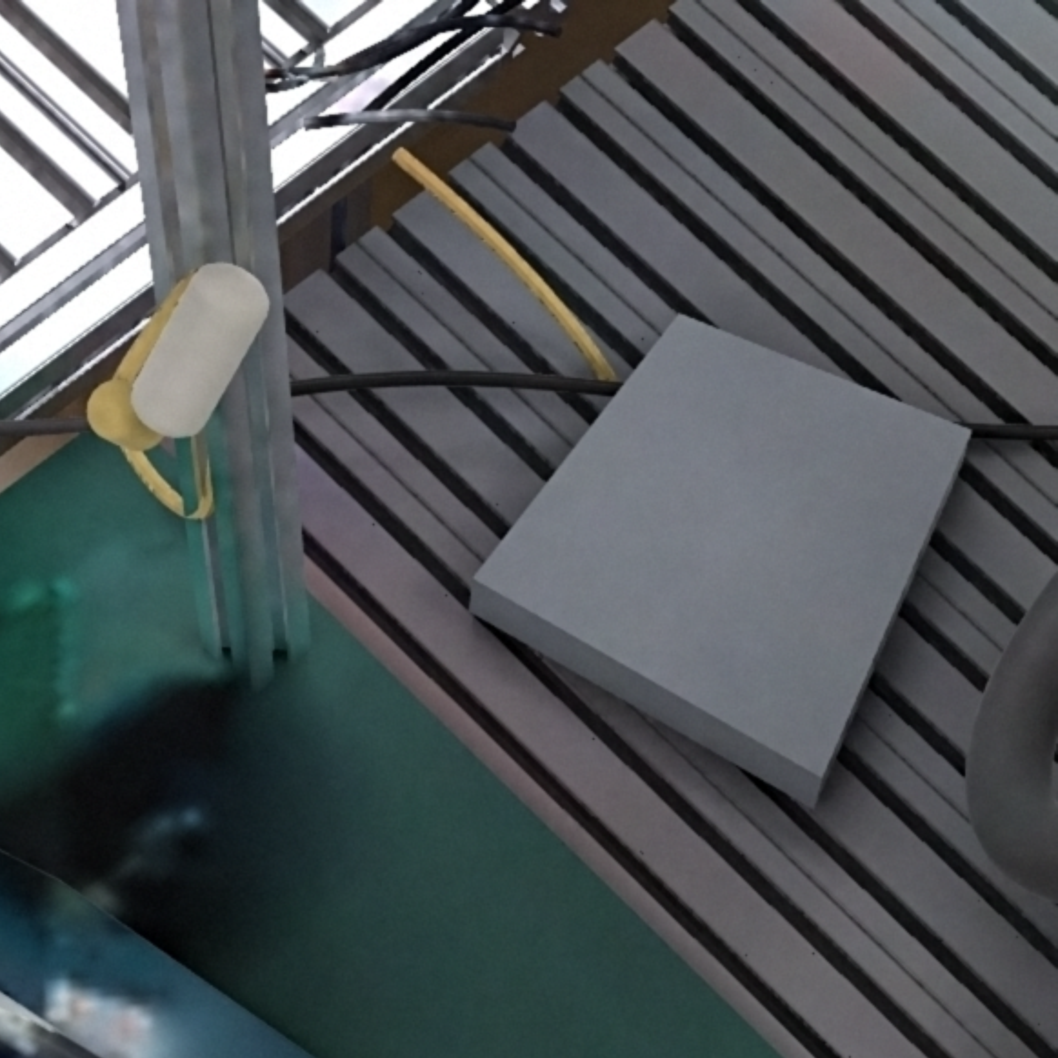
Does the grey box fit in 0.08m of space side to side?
No
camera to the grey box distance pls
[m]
1.66
